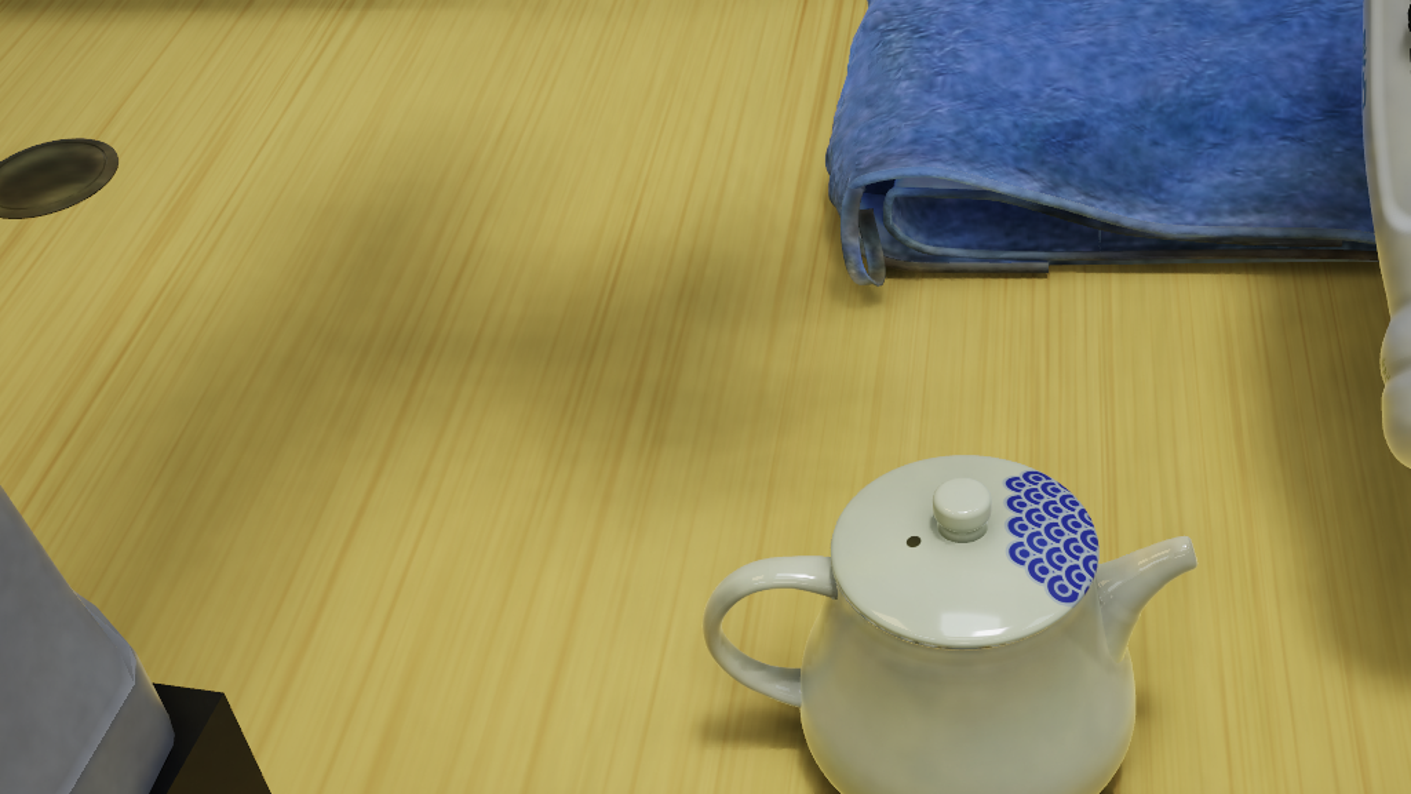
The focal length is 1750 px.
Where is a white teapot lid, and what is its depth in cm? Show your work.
Location: (987, 560)
Edges: (829, 551), (1099, 551)
Apparent span = 1099 − 829 = 270 px
Actual span ≈ 6.3 cm
Distance from the camera = focal length × actual span / apparent span = 1750 × 6.3 / 270 = 40.8 cm
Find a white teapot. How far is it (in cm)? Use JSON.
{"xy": [878, 728], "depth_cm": 41.7}
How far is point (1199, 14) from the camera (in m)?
0.66
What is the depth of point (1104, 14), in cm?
66.3
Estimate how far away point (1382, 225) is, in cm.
42.1
